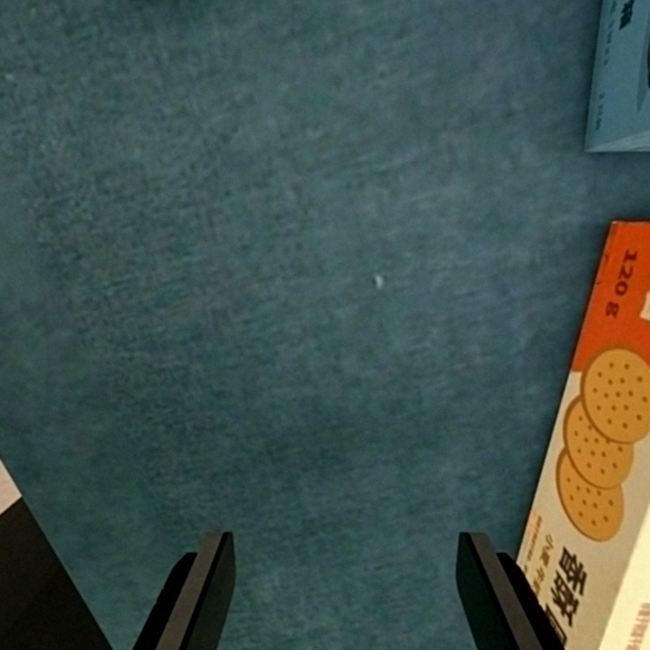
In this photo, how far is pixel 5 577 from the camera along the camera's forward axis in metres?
0.278

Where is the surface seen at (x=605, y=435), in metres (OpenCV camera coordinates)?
(0.103, 0.040, 0.132)

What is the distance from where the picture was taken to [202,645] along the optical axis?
92 millimetres

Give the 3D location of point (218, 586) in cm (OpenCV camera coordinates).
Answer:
(-2.8, 7.1, 10.3)

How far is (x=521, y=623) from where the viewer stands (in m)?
0.084

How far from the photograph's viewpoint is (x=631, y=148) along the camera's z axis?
0.409ft

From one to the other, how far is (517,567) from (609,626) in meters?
0.062

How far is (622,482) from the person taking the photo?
123mm

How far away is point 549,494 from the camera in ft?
0.523

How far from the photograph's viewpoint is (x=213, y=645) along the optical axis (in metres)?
0.099

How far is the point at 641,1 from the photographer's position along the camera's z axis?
4.14 inches

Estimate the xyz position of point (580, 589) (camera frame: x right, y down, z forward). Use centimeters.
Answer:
(9.8, 10.0, 13.8)

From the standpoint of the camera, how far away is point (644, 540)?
11.6 cm
